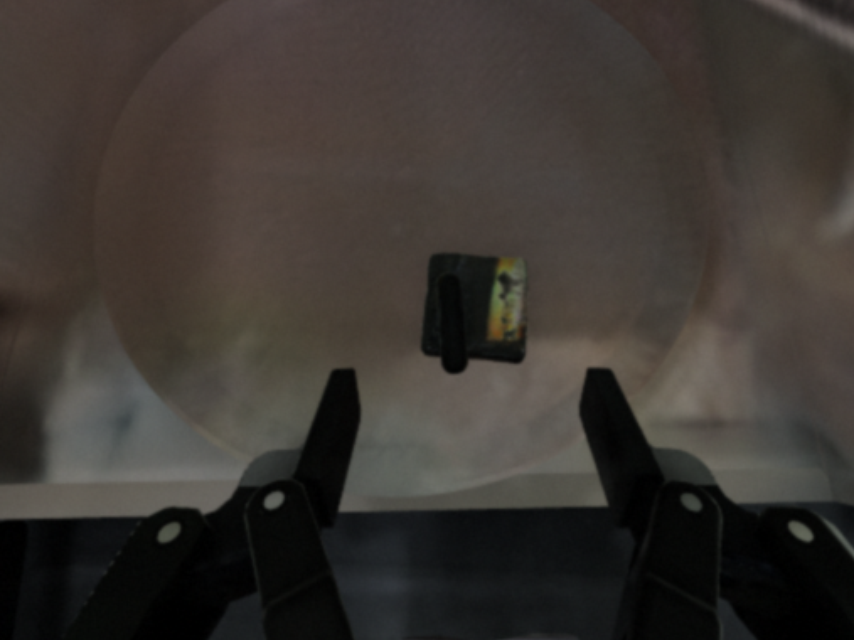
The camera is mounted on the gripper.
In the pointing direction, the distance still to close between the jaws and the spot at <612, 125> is 0.128 m.
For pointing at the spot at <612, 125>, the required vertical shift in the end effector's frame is up.
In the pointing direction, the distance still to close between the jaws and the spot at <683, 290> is 0.055 m.
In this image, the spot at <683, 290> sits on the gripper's right.
